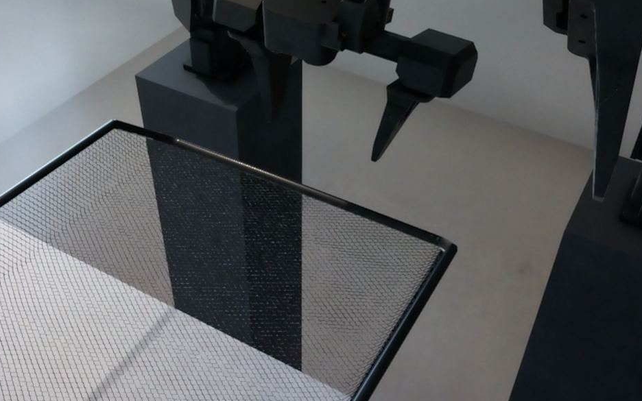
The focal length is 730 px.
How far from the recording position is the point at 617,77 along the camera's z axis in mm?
273

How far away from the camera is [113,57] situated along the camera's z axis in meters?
2.32

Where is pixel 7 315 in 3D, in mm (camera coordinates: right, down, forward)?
(-244, 89, 571)

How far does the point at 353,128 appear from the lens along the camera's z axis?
2.06 metres

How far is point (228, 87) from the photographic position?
822mm

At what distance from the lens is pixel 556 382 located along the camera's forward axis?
30.58 inches

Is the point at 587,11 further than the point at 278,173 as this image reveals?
No

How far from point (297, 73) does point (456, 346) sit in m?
0.82

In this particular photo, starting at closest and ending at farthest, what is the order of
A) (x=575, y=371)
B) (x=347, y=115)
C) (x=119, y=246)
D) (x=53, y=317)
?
(x=53, y=317) → (x=575, y=371) → (x=119, y=246) → (x=347, y=115)

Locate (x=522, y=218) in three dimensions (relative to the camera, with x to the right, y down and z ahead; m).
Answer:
(0.497, 0.044, 1.789)

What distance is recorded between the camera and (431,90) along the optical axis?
47.1cm

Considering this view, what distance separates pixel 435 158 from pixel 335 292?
558mm

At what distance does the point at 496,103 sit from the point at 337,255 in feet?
2.64

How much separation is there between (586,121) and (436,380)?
1.04 m

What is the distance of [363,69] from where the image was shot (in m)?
2.30

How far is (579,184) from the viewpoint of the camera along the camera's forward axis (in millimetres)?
1892

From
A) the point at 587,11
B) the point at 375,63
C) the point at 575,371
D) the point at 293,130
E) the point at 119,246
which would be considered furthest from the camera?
the point at 375,63

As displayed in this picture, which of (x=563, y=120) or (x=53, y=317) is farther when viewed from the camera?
(x=563, y=120)

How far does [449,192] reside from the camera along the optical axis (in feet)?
6.09

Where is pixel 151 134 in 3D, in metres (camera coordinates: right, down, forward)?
(-0.130, -0.051, 0.562)

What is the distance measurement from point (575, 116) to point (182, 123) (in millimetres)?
1573

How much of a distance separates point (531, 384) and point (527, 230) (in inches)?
39.45

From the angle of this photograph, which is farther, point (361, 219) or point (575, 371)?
point (361, 219)
